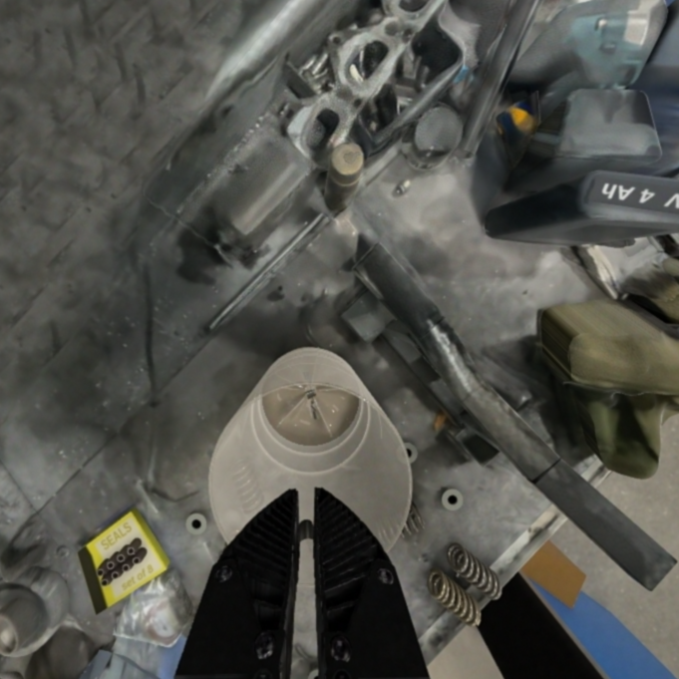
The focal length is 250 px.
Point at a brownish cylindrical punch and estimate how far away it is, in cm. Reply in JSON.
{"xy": [339, 181], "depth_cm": 24.8}
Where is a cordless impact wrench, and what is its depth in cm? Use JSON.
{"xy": [615, 48], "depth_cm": 23.7}
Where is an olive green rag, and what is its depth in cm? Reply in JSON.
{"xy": [642, 335], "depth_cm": 23.6}
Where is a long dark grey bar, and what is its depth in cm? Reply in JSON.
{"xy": [368, 315], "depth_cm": 28.5}
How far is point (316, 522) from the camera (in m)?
0.103
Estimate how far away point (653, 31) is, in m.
0.236
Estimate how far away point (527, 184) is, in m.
0.279
